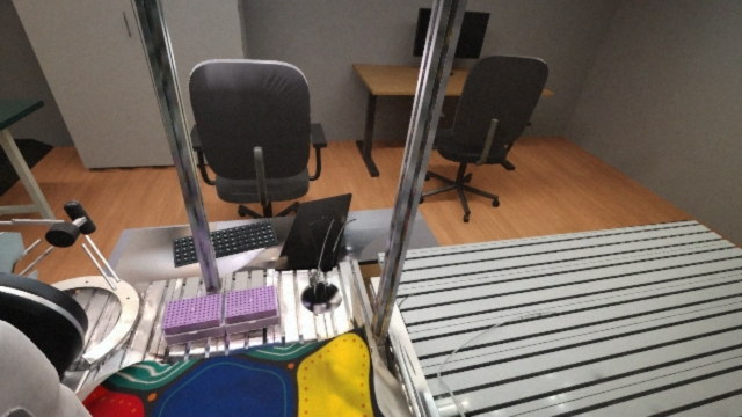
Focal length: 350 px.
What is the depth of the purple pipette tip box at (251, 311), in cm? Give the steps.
Actual size ≈ 10.1 cm
Edges: (247, 286), (254, 329)
Apparent size = sqrt((254 - 247)^2 + (329 - 286)^2) = 44 px
Depth = focal length * actual size / apparent size = 350 * 10.1 / 44 = 80.3 cm
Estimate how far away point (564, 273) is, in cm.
94.9
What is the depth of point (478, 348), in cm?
75.1
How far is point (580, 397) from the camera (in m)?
0.668
